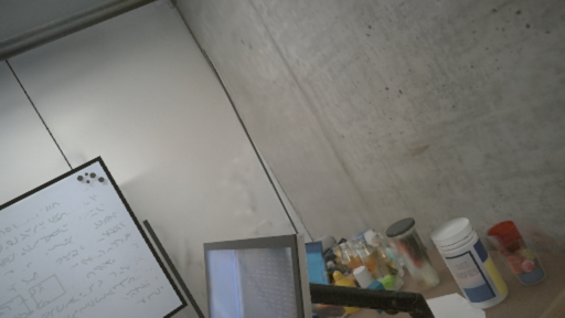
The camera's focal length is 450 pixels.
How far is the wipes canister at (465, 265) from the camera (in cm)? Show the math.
Actual size ≈ 10.1 cm
Edge pixels: (452, 274), (487, 253)
Size in the image = √((487 - 452)² + (274 - 253)²) = 41 px
Depth = focal length · actual size / size in the image = 450 · 10.1 / 41 = 110.9 cm
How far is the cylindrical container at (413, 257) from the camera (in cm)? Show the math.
Actual size ≈ 22.4 cm
Edge pixels: (397, 221), (427, 290)
Size in the image = √((427 - 397)² + (290 - 221)²) = 75 px
Depth = focal length · actual size / size in the image = 450 · 22.4 / 75 = 134.4 cm
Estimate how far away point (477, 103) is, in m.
1.163
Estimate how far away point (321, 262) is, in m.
1.908
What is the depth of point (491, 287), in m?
1.113
